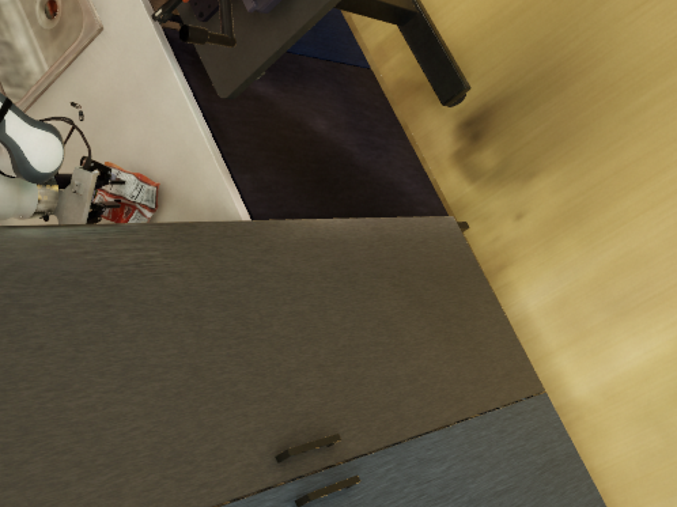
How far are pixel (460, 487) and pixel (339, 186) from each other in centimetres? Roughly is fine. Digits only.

67

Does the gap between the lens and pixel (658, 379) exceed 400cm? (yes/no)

no

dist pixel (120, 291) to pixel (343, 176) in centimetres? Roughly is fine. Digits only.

79

